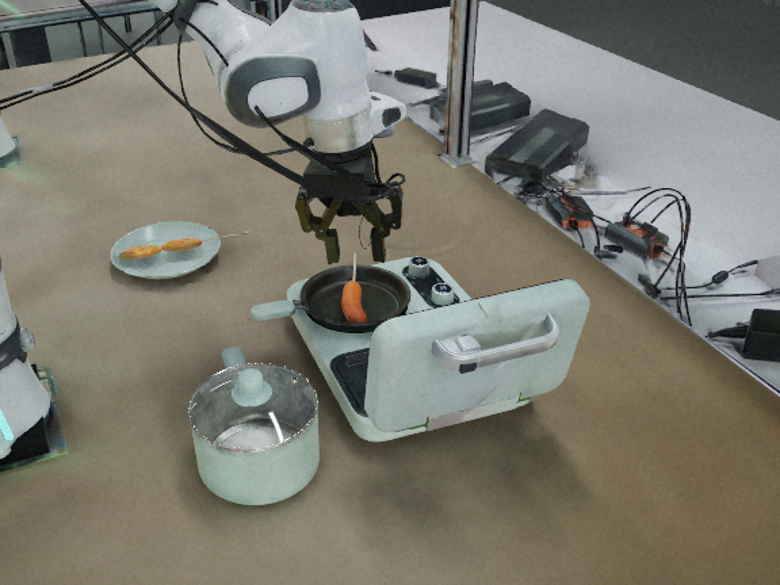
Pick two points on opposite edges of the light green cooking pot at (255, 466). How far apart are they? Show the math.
Real span: about 15.0 cm
Opposite edges: (197, 468), (319, 456)
Apparent span = sqrt((319 - 197)^2 + (468 - 456)^2) = 123 px
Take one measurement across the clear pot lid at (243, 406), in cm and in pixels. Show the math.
Real span: about 15.8 cm
Opposite edges: (188, 406), (317, 406)
Apparent span = 317 - 188 = 129 px
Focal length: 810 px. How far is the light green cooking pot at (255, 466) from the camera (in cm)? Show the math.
Depth = focal length * real span / apparent span = 810 * 15.0 / 123 = 98.8 cm
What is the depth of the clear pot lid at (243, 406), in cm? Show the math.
Depth = focal length * real span / apparent span = 810 * 15.8 / 129 = 99.2 cm
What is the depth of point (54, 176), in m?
1.817
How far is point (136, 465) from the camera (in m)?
1.042
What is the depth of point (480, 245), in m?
1.449
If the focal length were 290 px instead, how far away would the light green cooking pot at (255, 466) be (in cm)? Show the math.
Depth = focal length * real span / apparent span = 290 * 15.0 / 123 = 35.4 cm
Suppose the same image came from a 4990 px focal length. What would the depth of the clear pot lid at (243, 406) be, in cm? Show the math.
Depth = focal length * real span / apparent span = 4990 * 15.8 / 129 = 611.2 cm
